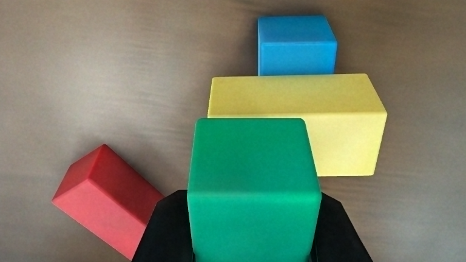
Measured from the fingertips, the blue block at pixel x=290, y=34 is 0.079 meters away.
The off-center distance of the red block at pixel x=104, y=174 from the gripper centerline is 0.071 meters left.
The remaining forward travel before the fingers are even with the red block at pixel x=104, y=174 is 0.071 meters.
